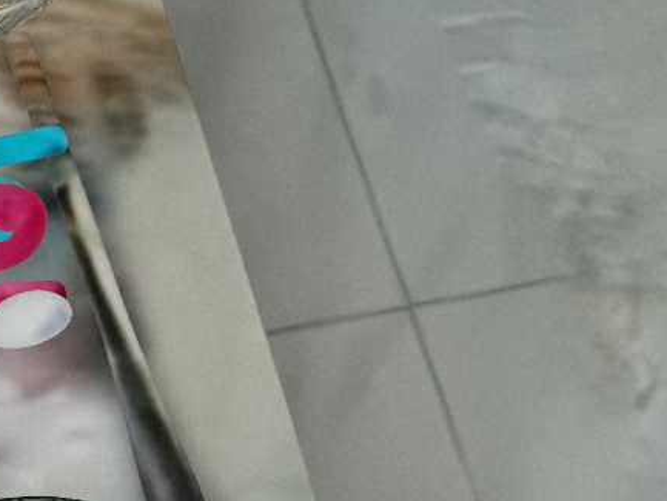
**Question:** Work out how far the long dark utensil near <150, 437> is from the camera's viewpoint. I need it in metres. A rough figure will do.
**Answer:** 0.7

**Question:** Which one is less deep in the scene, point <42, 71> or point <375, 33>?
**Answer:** point <42, 71>

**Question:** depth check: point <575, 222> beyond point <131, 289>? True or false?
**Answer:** True.

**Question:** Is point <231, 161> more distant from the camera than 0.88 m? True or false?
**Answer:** True.

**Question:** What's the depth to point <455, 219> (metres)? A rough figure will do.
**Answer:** 1.6

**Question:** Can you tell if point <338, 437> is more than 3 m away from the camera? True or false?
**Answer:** False.

